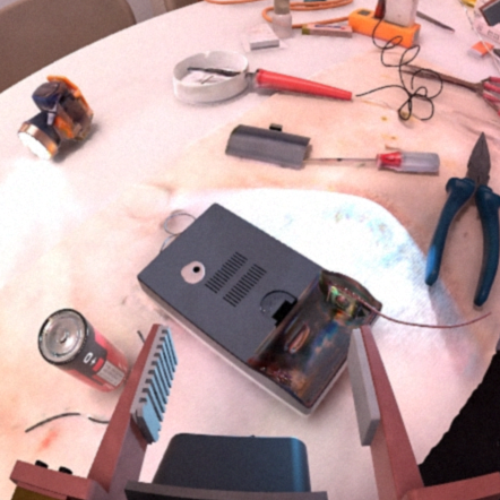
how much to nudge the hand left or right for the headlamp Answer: Left: 214 millimeters.
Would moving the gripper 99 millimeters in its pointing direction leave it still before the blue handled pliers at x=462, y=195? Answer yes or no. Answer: Yes.
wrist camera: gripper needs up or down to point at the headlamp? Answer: Up.
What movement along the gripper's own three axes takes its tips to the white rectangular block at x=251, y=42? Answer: Left: 29 millimeters / up: 117 millimeters / forward: 415 millimeters.
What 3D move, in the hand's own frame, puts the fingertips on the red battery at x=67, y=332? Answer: Left: 100 millimeters / down: 15 millimeters / forward: 18 millimeters.
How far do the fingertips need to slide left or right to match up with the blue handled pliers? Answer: Right: 152 millimeters.
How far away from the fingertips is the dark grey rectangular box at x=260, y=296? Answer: 64 millimeters.
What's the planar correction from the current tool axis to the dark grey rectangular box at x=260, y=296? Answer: Left: 3 millimeters / down: 22 millimeters.
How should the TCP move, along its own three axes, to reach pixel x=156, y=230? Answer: Left: 86 millimeters / down: 23 millimeters / forward: 140 millimeters.
